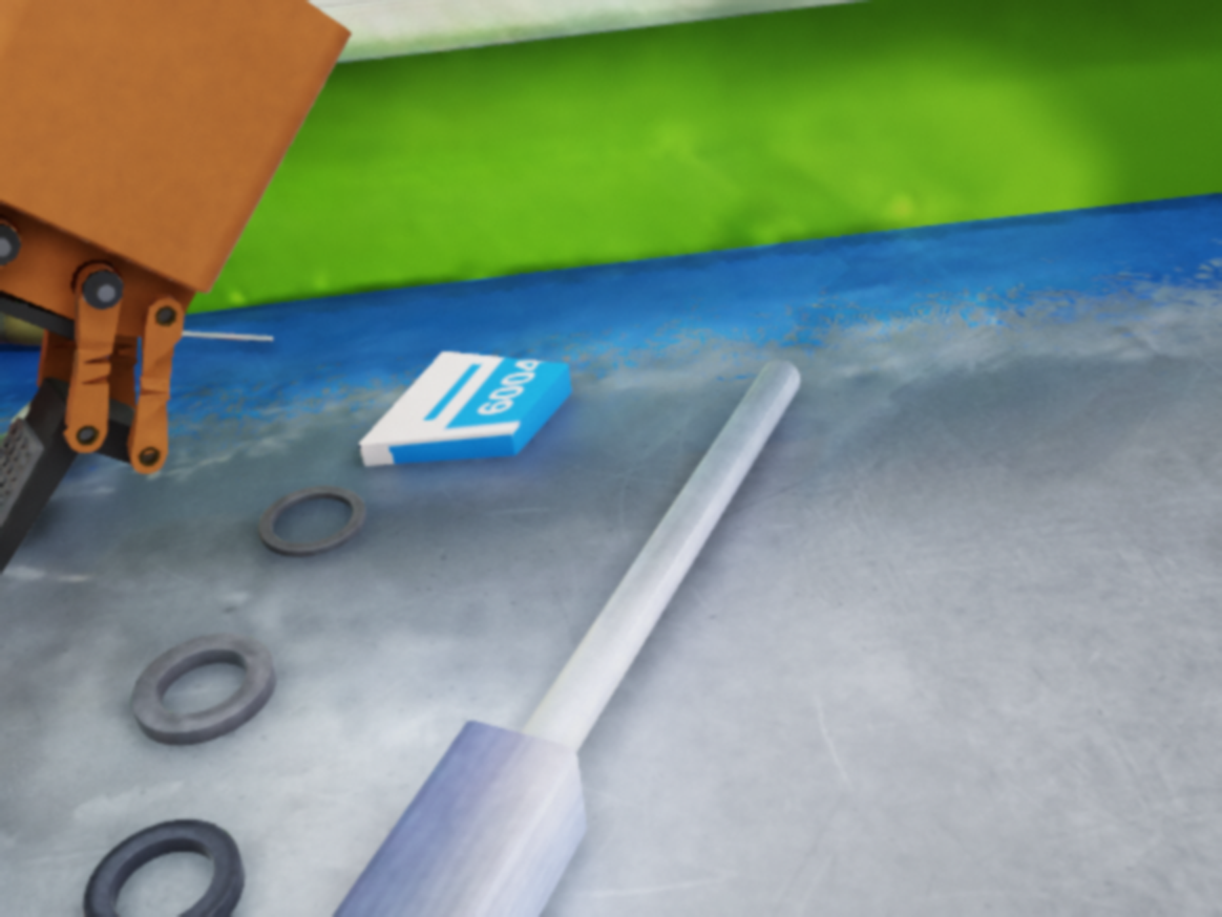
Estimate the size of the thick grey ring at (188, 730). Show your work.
True span ≈ 4.4 cm
Edges: (135, 722), (271, 654)
Span in the image = √((271 - 135)² + (722 - 654)²) = 152 px
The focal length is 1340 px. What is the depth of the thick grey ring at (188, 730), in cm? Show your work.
Depth = focal length · true span / span in the image = 1340 · 4.4 / 152 = 38.8 cm
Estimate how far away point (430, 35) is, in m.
0.522
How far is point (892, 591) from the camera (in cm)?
43.5
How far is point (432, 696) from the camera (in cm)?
41.3
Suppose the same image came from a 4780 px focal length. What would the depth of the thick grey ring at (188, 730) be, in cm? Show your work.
Depth = focal length · true span / span in the image = 4780 · 4.4 / 152 = 138.4 cm
